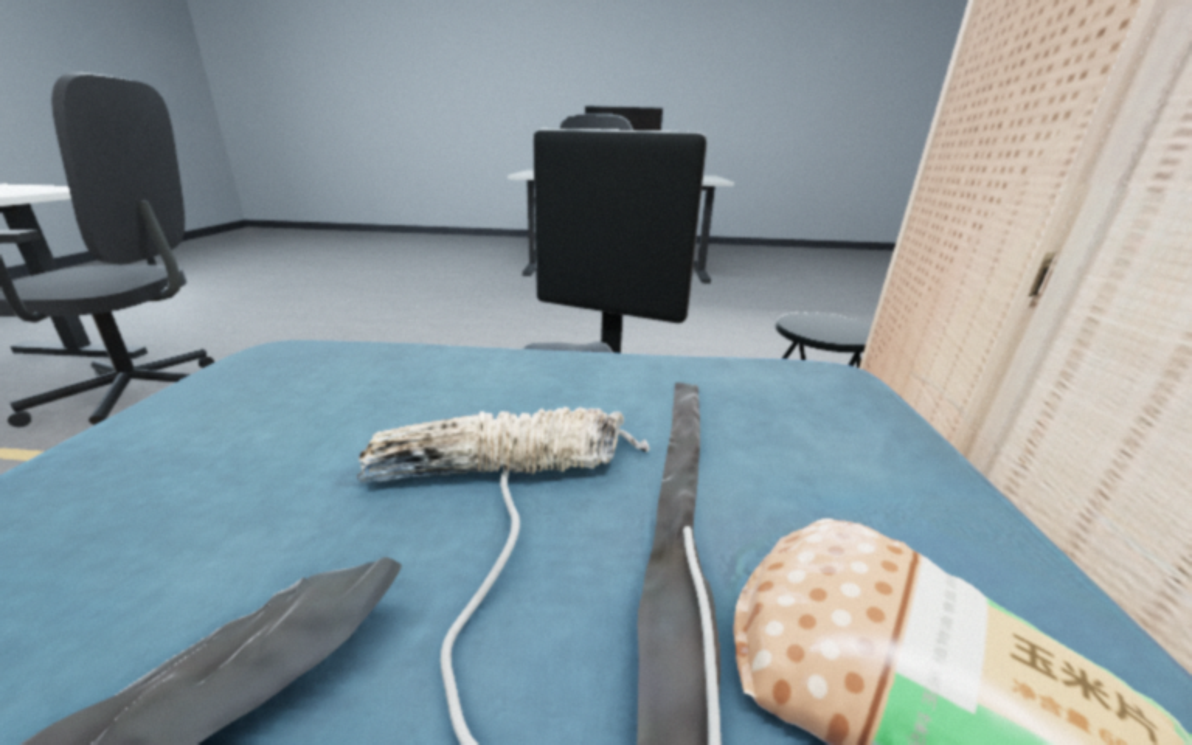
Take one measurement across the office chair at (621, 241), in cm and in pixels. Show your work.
Physical span ≈ 41.9 cm
Opposite edges: (535, 237), (695, 245)
Span in pixels = sqrt((695 - 535)^2 + (245 - 237)^2) = 160 px
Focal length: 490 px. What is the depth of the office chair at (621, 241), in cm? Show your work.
Depth = focal length * physical span / span in pixels = 490 * 41.9 / 160 = 128.3 cm
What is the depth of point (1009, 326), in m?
0.504
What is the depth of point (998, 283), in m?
0.549
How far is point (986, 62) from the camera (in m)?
0.697
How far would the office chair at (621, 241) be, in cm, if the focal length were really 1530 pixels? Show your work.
Depth = focal length * physical span / span in pixels = 1530 * 41.9 / 160 = 400.7 cm
